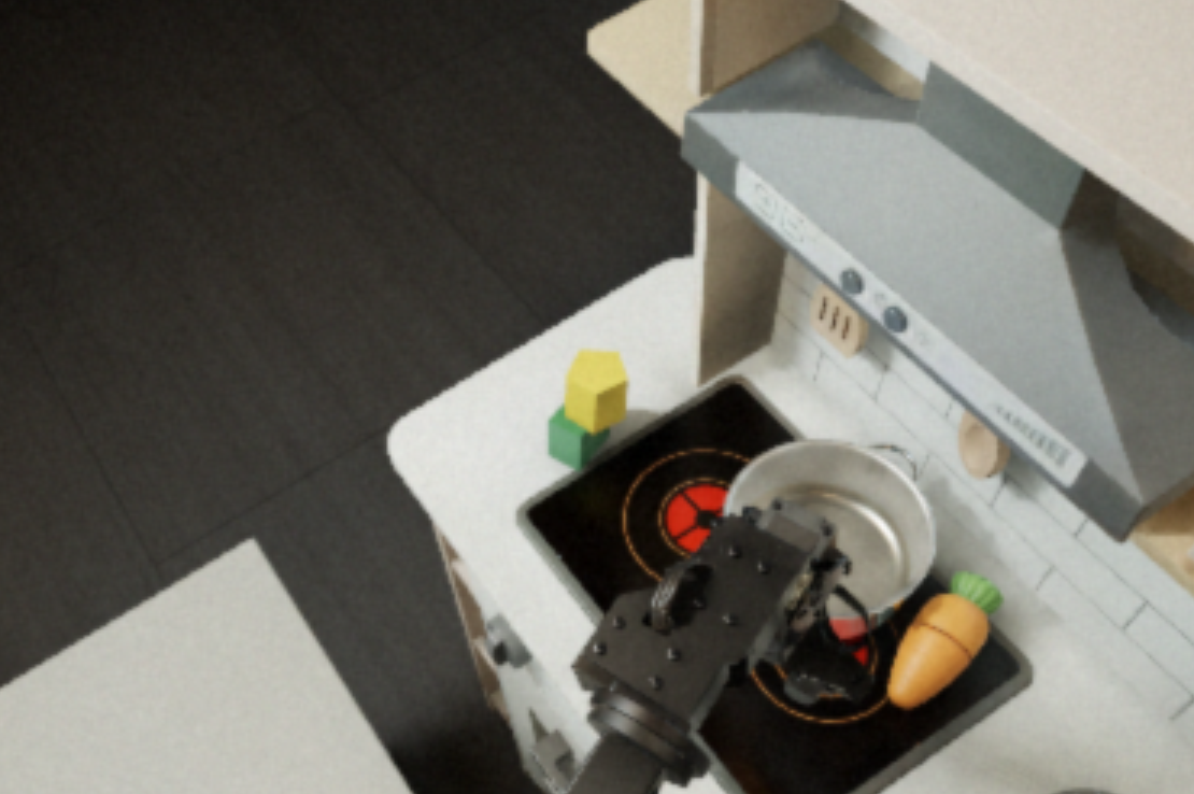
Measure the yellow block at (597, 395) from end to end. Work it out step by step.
Actual span ≈ 5.4 cm
Edges: (597, 348), (597, 431)
Span in pixels = 431 - 348 = 83 px
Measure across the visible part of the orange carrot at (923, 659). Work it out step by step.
Actual span ≈ 4.8 cm
Edges: (887, 696), (948, 636)
Span in pixels = sqrt((948 - 887)^2 + (696 - 636)^2) = 86 px
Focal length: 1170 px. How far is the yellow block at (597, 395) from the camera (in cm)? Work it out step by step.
Distance = focal length * actual span / span in pixels = 1170 * 5.4 / 83 = 76.1 cm
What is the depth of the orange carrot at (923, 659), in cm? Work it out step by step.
Distance = focal length * actual span / span in pixels = 1170 * 4.8 / 86 = 65.3 cm
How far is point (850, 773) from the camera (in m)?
0.67
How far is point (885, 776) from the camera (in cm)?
66.6
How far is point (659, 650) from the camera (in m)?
0.42
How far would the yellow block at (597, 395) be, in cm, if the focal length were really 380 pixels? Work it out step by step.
Distance = focal length * actual span / span in pixels = 380 * 5.4 / 83 = 24.7 cm
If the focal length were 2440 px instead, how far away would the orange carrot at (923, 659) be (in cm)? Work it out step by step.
Distance = focal length * actual span / span in pixels = 2440 * 4.8 / 86 = 136.2 cm
